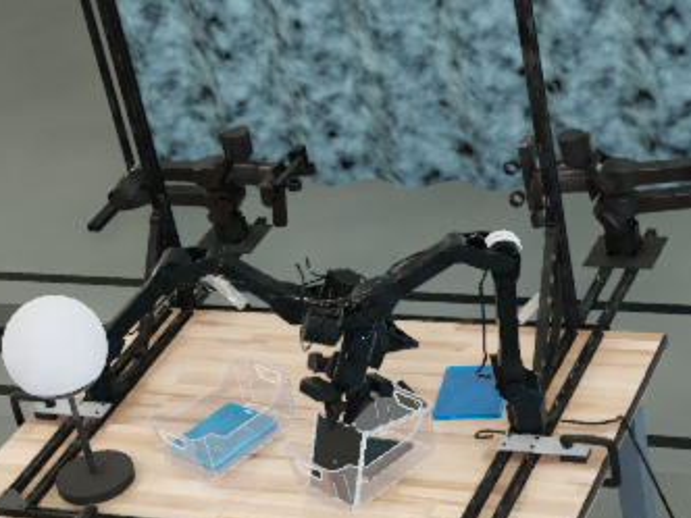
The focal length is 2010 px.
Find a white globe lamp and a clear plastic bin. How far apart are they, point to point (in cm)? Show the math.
White globe lamp: at (69, 358), depth ≈ 364.2 cm
Clear plastic bin: at (200, 458), depth ≈ 377.9 cm
Gap across the image ≈ 29.4 cm
Depth gap = 377.9 − 364.2 = 13.7 cm
Distance = √(gap across the image² + depth gap²) = √(29.4² + 13.7²) = 32.4 cm
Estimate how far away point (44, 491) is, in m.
3.885
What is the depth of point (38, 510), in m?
3.811
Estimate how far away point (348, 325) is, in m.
3.538
